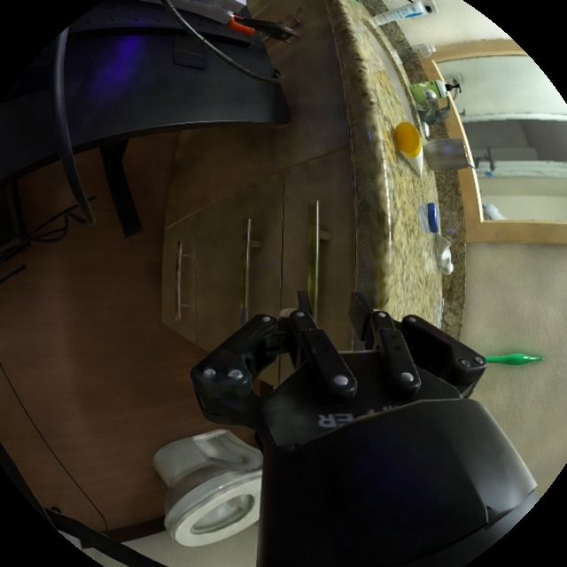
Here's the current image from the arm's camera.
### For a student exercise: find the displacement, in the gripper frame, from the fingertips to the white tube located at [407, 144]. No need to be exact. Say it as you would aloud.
four inches to the right, six inches up and four inches forward

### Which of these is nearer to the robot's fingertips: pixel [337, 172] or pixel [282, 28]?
pixel [337, 172]

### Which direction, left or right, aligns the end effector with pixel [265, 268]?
left

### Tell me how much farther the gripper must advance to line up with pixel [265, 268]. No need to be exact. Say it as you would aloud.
seven inches

